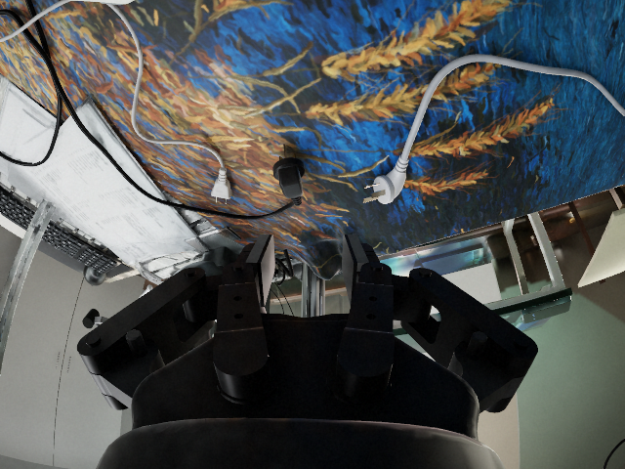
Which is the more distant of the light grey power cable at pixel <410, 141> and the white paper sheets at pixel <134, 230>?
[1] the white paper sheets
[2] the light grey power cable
1
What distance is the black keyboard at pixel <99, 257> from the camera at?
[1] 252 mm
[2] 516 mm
2
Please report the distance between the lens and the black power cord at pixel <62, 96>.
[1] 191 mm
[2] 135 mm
1
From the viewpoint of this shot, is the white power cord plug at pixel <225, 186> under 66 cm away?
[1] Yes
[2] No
1
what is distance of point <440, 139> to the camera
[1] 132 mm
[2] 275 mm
2
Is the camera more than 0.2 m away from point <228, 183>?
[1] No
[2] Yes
2
